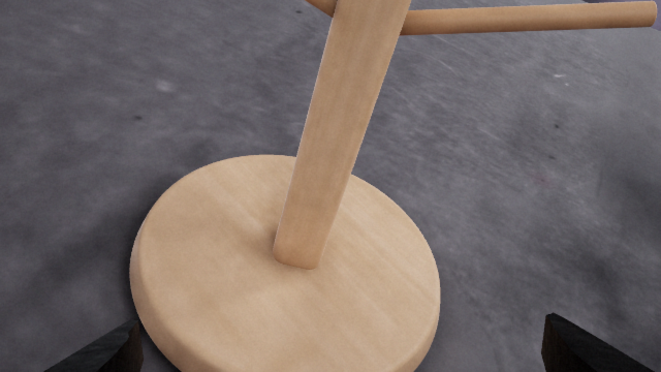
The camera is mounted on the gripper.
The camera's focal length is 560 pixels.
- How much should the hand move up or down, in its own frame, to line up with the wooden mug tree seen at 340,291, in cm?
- down 6.2 centimeters
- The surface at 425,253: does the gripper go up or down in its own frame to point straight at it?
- down
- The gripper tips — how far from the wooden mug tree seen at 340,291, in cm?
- about 14.6 centimeters
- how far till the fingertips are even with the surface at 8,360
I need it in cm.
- about 8.3 centimeters
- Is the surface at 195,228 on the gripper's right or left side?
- left
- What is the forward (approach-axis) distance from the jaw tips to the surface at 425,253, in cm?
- about 16.8 centimeters
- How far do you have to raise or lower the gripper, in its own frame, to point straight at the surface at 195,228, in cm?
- down 3.7 centimeters
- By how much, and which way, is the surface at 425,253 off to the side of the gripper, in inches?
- right 1.9 inches
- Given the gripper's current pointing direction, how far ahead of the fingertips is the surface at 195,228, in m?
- about 0.149 meters
